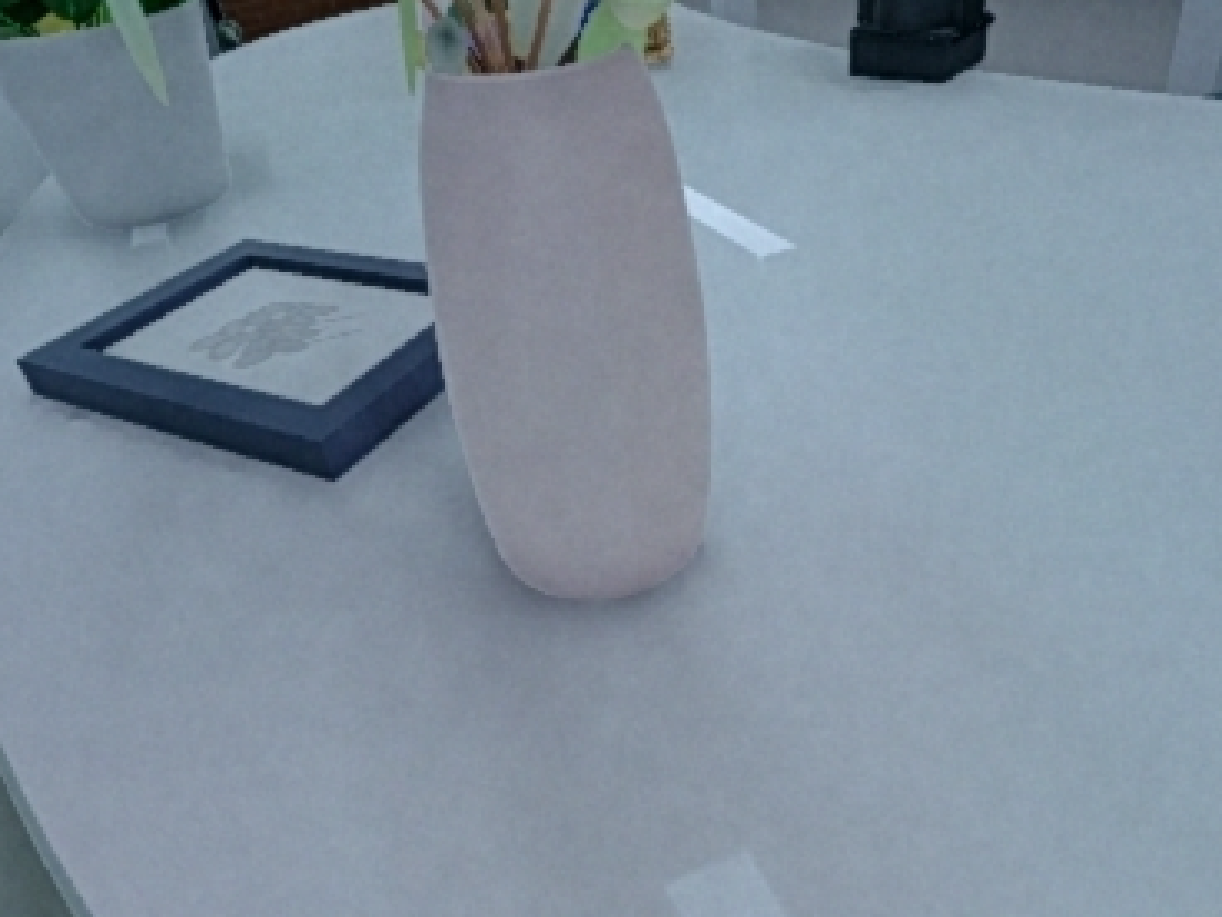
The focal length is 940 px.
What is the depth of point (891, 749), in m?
0.185
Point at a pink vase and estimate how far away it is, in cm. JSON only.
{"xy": [549, 284], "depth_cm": 17.8}
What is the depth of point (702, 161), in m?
0.488
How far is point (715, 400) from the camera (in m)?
0.297
